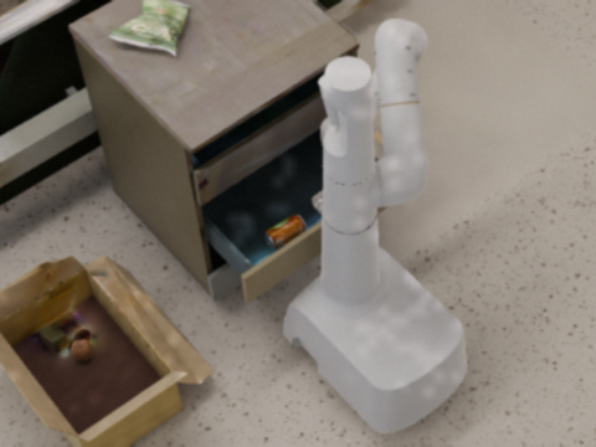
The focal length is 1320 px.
Prompt: distance camera the green chip bag @ [167, 15]
Report lengths in m.
Response: About 3.87 metres

Prompt: Depth of the open cardboard box @ [130, 297] from the viewer? Report lengths in m.
Response: About 4.15 metres

Prompt: Could you estimate how far the surface at [158, 184] is from the camera? Report lengths in m.
Response: About 4.08 metres

Prompt: Find the depth of the surface at [117, 40]. Report lengths in m.
Response: About 3.85 metres

Prompt: Please verify whether the lens is less than 2.4 metres from the surface at [103, 226].
Response: No

Prompt: In this picture, how far from the camera is the surface at [283, 237]? Report lengths in m.
Response: About 4.03 metres

Prompt: What's the z-distance of the surface at [539, 18] from the camera? Report lengths in m.
Response: About 5.05 metres

